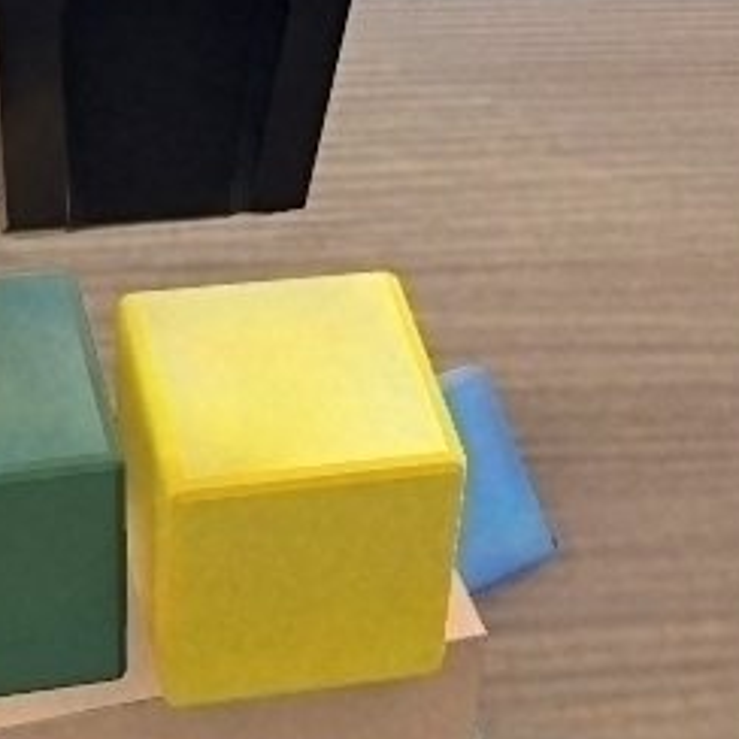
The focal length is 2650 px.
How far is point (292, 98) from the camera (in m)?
0.203
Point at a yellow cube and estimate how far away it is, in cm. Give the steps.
Pixel: (277, 564)
Endpoints: (276, 282), (313, 690)
Apparent span = sqrt((313 - 276)^2 + (690 - 282)^2) = 410 px
True span ≈ 4.1 cm
Distance from the camera = focal length * true span / apparent span = 2650 * 4.1 / 410 = 26.5 cm
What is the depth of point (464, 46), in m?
0.461
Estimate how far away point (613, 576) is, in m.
0.370
